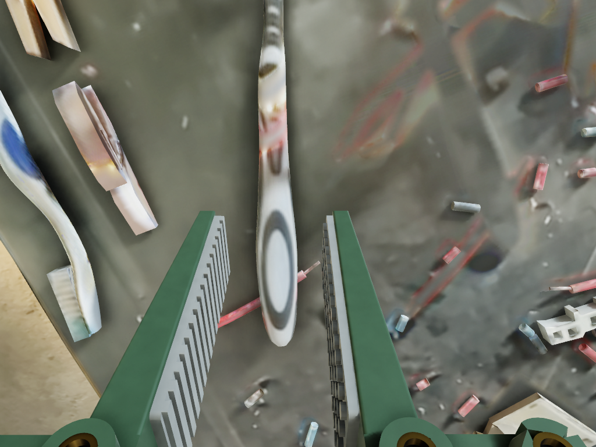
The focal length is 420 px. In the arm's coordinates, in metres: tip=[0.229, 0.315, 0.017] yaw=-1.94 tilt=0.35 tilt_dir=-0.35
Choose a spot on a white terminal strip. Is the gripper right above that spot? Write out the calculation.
White terminal strip: pixel (554, 328)
Where the gripper would land: (279, 226)
Offset right in the picture ≈ 0.116 m
Offset up in the picture ≈ -0.044 m
Picture right, in the arm's axes = (cos(yaw), sin(yaw)) = (cos(-1.94), sin(-1.94)) = (-0.361, -0.933)
Picture up, in the arm's axes = (-sin(yaw), cos(yaw)) = (0.933, -0.361)
Move = offset right * picture right + offset up * picture up = 0.116 * (-0.361, -0.933) + (-0.044) * (0.933, -0.361) = (-0.083, -0.092) m
New position = tip + move = (0.229, 0.315) + (-0.083, -0.092) = (0.146, 0.223) m
Length of the move = sqrt((-0.083)^2 + (-0.092)^2) = 0.124 m
Lined up (within 0.02 m)? 0.124 >= 0.02, so no
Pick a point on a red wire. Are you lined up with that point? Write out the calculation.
Red wire: pixel (582, 288)
Where the gripper would land: (279, 226)
Offset right in the picture ≈ 0.127 m
Offset up in the picture ≈ -0.028 m
Picture right, in the arm's axes = (cos(yaw), sin(yaw)) = (cos(-1.94), sin(-1.94)) = (-0.361, -0.933)
Picture up, in the arm's axes = (-sin(yaw), cos(yaw)) = (0.933, -0.361)
Move = offset right * picture right + offset up * picture up = 0.127 * (-0.361, -0.933) + (-0.028) * (0.933, -0.361) = (-0.072, -0.108) m
New position = tip + move = (0.229, 0.315) + (-0.072, -0.108) = (0.157, 0.207) m
Length of the move = sqrt((-0.072)^2 + (-0.108)^2) = 0.130 m
Lined up (within 0.02 m)? 0.130 >= 0.02, so no
